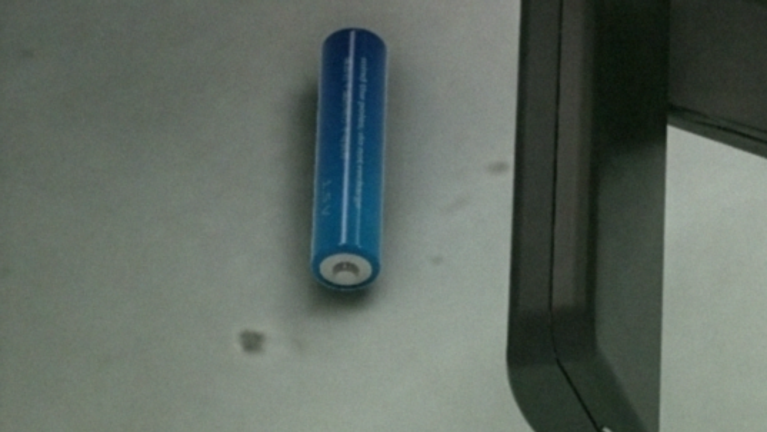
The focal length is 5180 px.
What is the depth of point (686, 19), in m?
0.670
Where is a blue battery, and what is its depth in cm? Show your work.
Location: (354, 195)
Edge pixels: (315, 157), (383, 160)
Size in pixels = √((383 − 315)² + (160 − 157)²) = 68 px
True size ≈ 1.0 cm
Depth = focal length × true size / size in pixels = 5180 × 1.0 / 68 = 76.2 cm
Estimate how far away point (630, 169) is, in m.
0.637
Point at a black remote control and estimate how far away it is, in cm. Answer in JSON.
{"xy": [593, 265], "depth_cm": 61.4}
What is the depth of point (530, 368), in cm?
61.4
